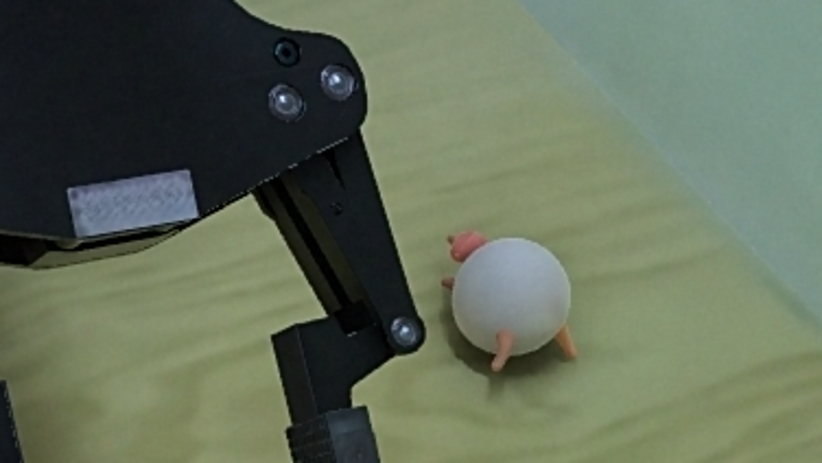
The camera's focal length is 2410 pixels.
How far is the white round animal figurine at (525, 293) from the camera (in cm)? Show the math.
Real size ≈ 2.7 cm
Edge pixels: (452, 306), (570, 286)
Apparent size = √((570 − 452)² + (306 − 286)²) = 120 px
Distance from the camera = focal length × real size ÷ apparent size = 2410 × 2.7 ÷ 120 = 54.2 cm
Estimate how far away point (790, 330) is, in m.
0.58
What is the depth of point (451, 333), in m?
0.57
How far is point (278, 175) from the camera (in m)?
0.41
